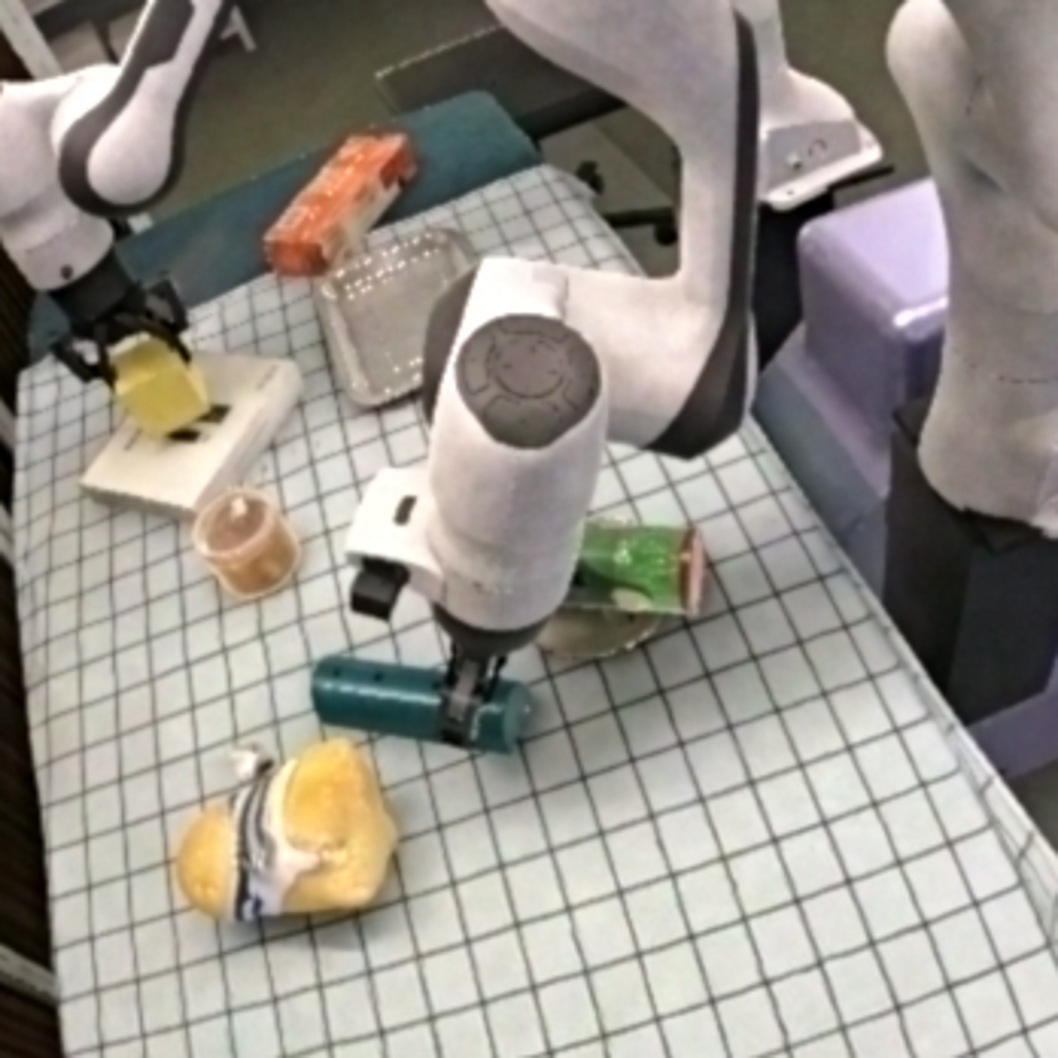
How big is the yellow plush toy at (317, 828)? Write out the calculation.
Actual span ≈ 14.9 cm
Endpoints: (186, 833), (395, 826)
Apparent span = √((395 - 186)² + (833 - 826)²) = 209 px
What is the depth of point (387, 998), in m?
0.735
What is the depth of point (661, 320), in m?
0.542
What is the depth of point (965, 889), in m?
0.647
